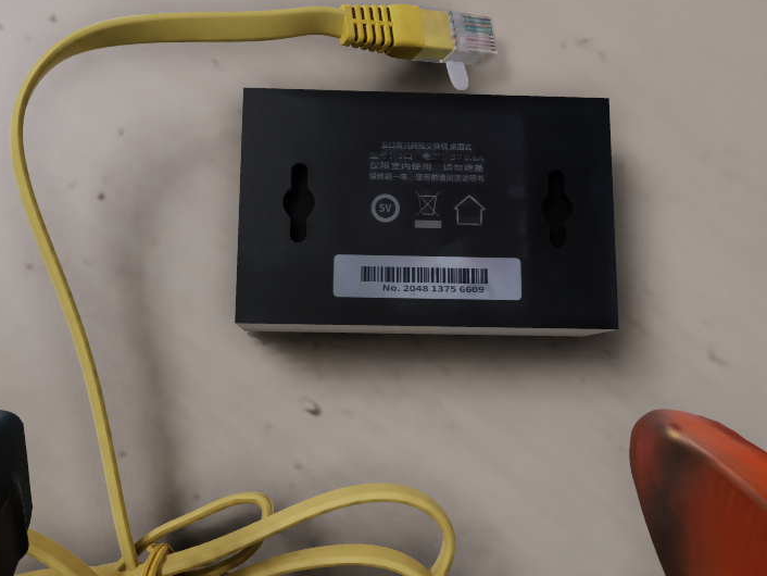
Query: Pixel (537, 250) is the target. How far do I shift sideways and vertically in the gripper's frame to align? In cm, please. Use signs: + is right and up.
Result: [4.2, 1.4]
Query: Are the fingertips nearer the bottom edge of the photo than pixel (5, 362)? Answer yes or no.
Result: Yes.
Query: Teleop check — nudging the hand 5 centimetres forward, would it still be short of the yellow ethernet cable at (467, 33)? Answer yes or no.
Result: Yes.
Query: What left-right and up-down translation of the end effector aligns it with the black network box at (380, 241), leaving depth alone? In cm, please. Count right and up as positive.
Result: [0.8, 1.7]
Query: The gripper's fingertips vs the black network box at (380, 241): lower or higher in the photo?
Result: Lower.
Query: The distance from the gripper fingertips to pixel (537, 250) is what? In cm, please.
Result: 7.0
